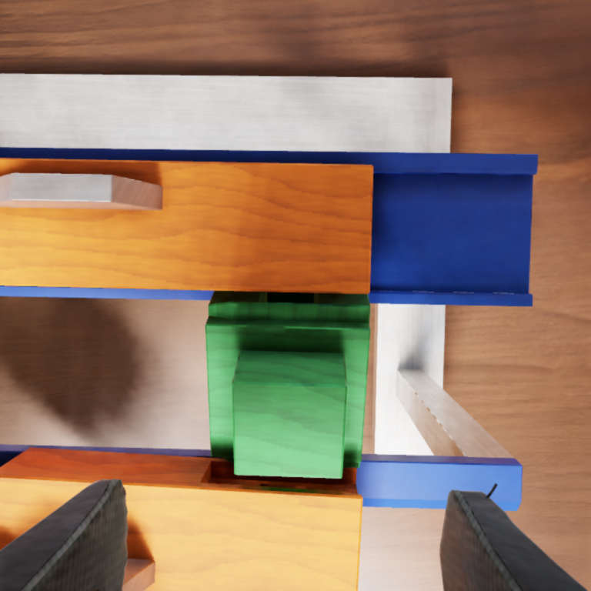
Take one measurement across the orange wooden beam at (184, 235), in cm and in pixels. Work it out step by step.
True size ≈ 2.6 cm
Edge pixels: (184, 290), (186, 161)
Size in the image = √((186 - 184)² + (290 - 161)²) = 129 px
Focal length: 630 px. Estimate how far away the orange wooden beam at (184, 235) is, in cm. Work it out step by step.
Depth = focal length · true size / size in the image = 630 · 2.6 / 129 = 12.7 cm
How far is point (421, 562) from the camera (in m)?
0.304
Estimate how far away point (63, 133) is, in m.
0.283
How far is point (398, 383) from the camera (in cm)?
27.8
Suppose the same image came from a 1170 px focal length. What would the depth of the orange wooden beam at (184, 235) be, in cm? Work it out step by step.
Depth = focal length · true size / size in the image = 1170 · 2.6 / 129 = 23.6 cm
